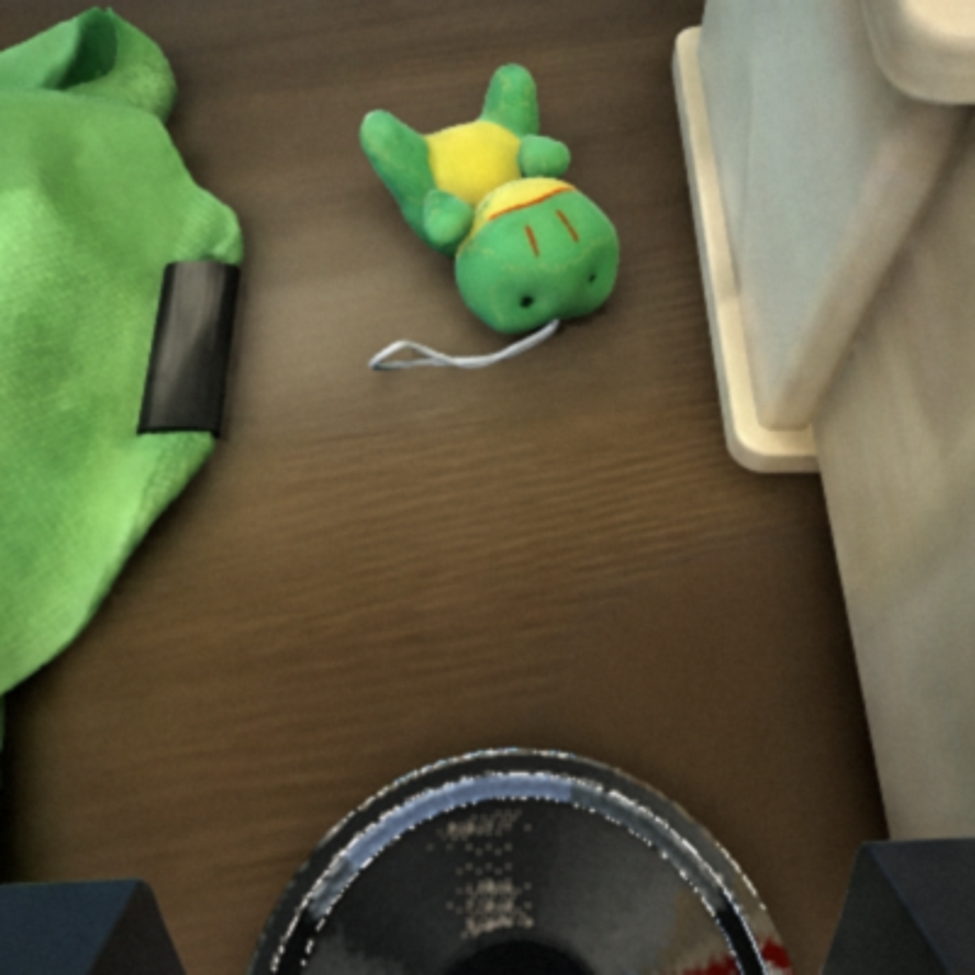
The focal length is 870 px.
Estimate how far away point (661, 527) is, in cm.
19.5
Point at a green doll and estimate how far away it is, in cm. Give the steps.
Position in the image: (461, 184)
Opposite edges: (486, 95), (495, 362)
Span in pixels = √((495 - 486)² + (362 - 95)²) = 267 px
True span ≈ 7.1 cm
Depth = focal length × true span / span in pixels = 870 × 7.1 / 267 = 23.1 cm
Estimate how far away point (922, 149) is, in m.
0.13
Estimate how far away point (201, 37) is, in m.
0.28
